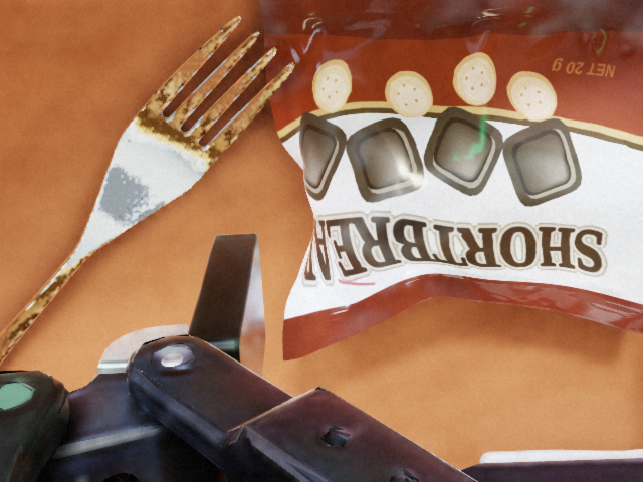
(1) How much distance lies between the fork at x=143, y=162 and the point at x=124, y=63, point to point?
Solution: approximately 1.0 inches
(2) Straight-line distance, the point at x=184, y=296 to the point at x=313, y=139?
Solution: approximately 2.7 inches
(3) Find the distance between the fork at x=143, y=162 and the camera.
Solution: approximately 9.2 inches
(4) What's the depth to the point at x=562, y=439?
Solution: approximately 10.8 inches
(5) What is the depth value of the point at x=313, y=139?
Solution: approximately 8.3 inches
